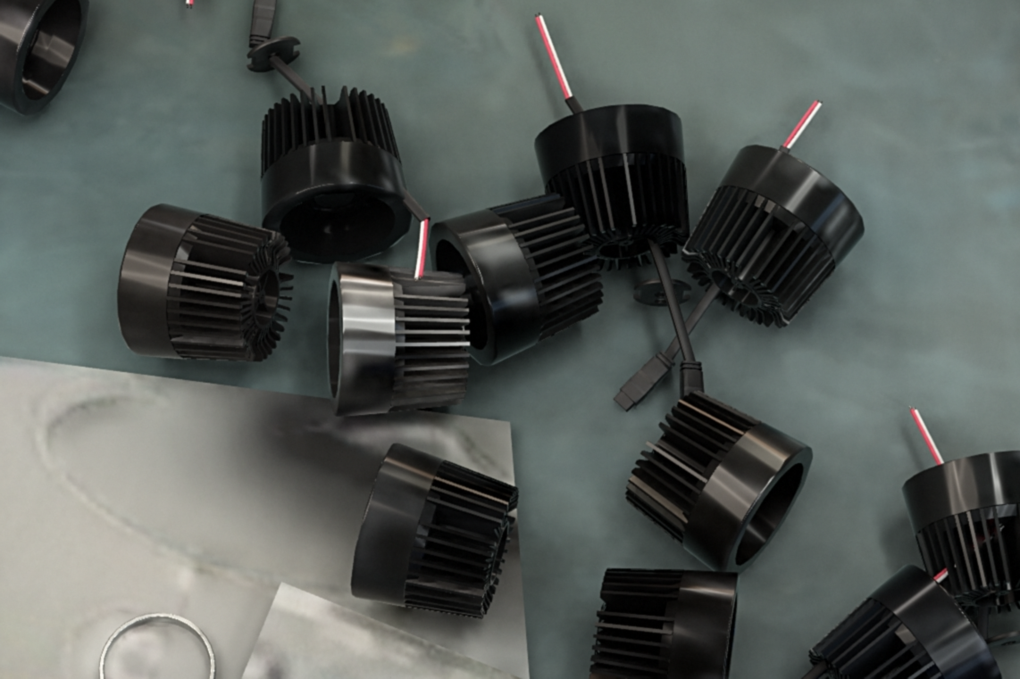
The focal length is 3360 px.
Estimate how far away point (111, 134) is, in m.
1.38
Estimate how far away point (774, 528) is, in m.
1.31
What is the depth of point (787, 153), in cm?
132.9
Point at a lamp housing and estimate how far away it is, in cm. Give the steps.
Location: (757, 236)
Opposite edges: (710, 199), (829, 276)
Apparent size = √((829 − 710)² + (276 − 199)²) = 142 px
Physical size ≈ 5.7 cm
Distance = focal length × physical size ÷ apparent size = 3360 × 5.7 ÷ 142 = 134.9 cm
